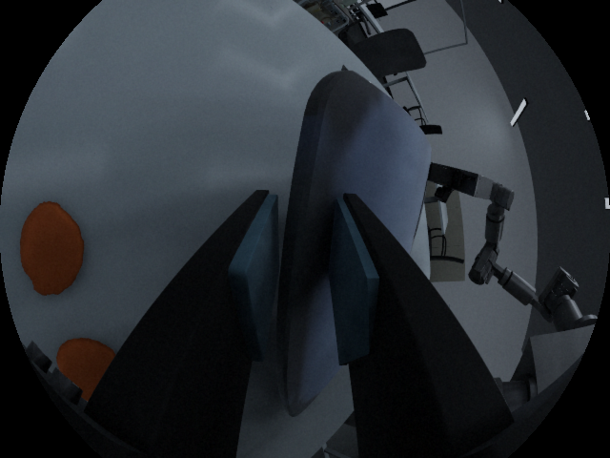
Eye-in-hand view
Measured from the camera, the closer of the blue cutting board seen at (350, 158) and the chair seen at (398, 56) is the blue cutting board.
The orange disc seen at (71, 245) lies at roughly 5.7 cm from the camera.
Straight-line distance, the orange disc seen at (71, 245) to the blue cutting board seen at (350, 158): 13.4 cm.
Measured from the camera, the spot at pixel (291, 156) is 19.3 cm away.
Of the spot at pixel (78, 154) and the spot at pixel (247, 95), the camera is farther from the spot at pixel (247, 95).
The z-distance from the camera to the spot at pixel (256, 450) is 11.5 cm.
